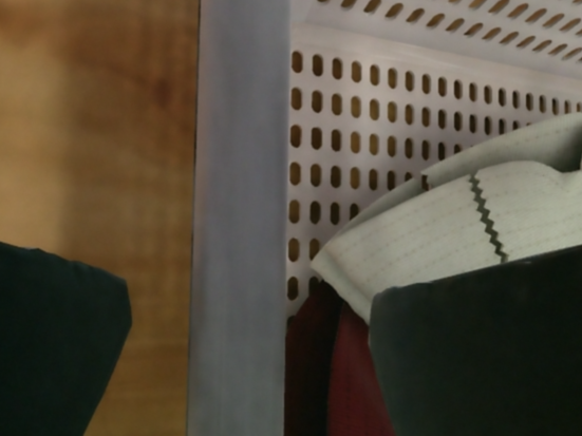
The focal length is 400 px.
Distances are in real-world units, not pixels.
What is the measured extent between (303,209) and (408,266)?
5.6 centimetres

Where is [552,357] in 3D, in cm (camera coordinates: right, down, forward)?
(2.0, 1.0, 3.1)

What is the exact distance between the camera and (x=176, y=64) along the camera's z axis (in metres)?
0.159

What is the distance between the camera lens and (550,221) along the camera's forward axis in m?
0.122

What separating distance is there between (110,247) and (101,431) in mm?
67

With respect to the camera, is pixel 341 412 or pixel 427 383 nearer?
pixel 427 383

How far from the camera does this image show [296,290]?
0.174 m

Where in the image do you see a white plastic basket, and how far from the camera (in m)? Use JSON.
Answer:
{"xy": [254, 185], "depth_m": 0.056}

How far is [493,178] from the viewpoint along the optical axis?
4.96 inches

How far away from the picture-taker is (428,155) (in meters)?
0.202

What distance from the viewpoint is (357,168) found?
0.181 metres

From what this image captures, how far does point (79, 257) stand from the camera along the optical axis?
5.63 inches

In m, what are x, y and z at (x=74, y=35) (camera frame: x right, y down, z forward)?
(-0.080, -0.068, 0.145)

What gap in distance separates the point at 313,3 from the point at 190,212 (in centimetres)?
9.6

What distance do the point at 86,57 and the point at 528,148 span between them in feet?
0.519

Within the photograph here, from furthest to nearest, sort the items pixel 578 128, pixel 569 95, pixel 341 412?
pixel 569 95 > pixel 578 128 > pixel 341 412

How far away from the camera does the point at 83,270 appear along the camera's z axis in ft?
0.195

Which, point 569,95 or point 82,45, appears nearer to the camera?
point 82,45
